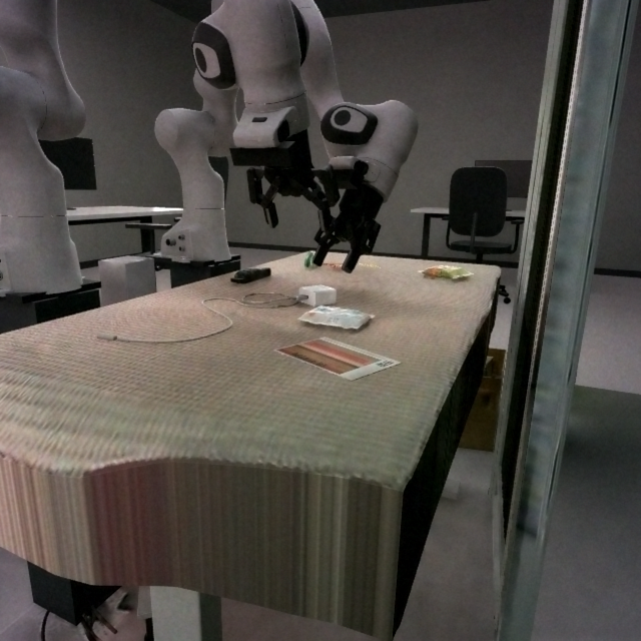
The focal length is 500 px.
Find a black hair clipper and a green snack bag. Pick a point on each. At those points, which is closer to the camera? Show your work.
Black hair clipper: pixel (244, 278), depth ≈ 108.0 cm
Green snack bag: pixel (438, 272), depth ≈ 120.5 cm
Comparison: 108.0 < 120.5
Answer: black hair clipper
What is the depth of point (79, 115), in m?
0.957
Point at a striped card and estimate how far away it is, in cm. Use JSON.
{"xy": [347, 360], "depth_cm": 62.0}
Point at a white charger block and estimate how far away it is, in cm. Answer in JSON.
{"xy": [317, 297], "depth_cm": 89.9}
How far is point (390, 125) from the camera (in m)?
0.916
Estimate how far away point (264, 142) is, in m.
0.653
